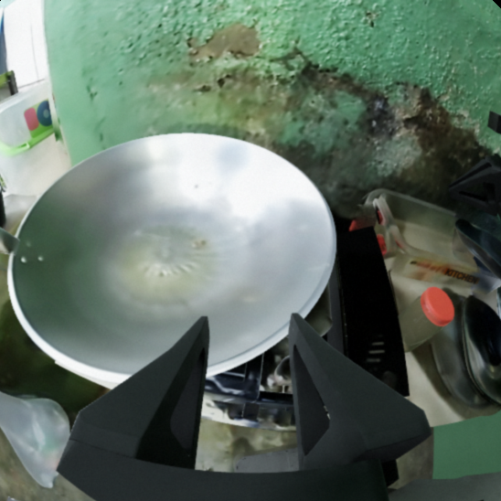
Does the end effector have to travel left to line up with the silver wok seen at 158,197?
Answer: Yes
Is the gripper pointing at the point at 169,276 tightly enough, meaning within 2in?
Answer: No
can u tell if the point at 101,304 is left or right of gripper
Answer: I'm going with left.
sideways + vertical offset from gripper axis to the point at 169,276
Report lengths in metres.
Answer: It's 0.089m to the left and 0.066m down in the gripper's frame.
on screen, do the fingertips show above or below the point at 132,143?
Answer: The fingertips appear below the point at 132,143 in the picture.
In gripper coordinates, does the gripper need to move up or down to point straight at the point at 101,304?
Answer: In the gripper frame, pointing straight at the point at 101,304 requires the gripper to move down.
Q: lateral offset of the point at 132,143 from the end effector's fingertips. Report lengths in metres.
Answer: Looks like 0.170m to the left.
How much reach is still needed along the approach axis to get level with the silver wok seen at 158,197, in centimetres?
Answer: That'd be 23.8cm.
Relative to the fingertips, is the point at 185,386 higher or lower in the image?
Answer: In the image, the point at 185,386 appears lower than the fingertips.
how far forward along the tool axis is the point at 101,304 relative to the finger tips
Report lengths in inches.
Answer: 2.9in in the pointing direction.
